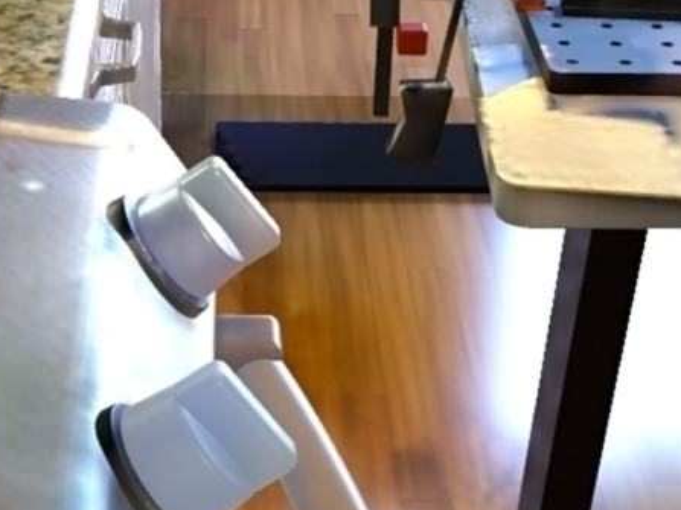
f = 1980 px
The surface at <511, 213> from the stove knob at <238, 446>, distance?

0.313 m.

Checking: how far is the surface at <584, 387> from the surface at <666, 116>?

0.483 m.

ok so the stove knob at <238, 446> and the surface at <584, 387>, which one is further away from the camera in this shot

The surface at <584, 387>.

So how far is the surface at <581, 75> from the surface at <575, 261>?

0.459 m.

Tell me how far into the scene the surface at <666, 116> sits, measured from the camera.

0.906 m.

